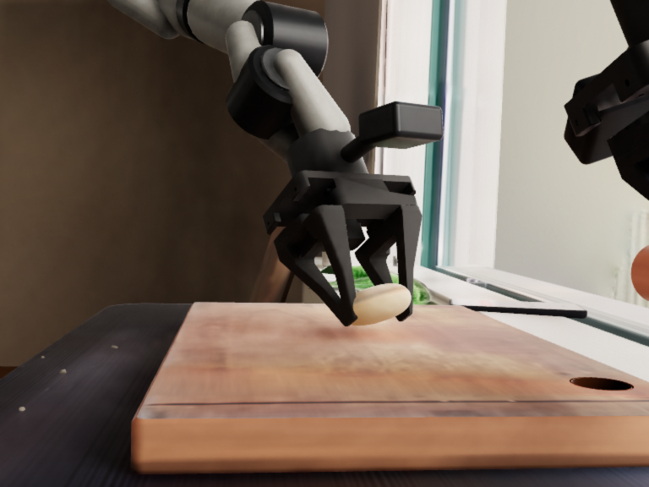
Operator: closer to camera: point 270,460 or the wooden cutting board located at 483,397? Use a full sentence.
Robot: In the depth comparison of point 270,460 and the wooden cutting board located at 483,397, the closer one is point 270,460.
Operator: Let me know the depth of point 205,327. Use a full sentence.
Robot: Seen from the camera, point 205,327 lies at a depth of 21.2 in.
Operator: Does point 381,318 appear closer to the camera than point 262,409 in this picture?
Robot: no
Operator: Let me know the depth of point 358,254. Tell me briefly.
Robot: Point 358,254 sits 22.6 in from the camera.
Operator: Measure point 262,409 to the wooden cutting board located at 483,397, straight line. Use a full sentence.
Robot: The vector from point 262,409 to the wooden cutting board located at 483,397 has a length of 4.2 in.
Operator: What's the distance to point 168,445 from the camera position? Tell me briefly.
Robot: Along the camera's viewing axis, point 168,445 is 11.7 in out.
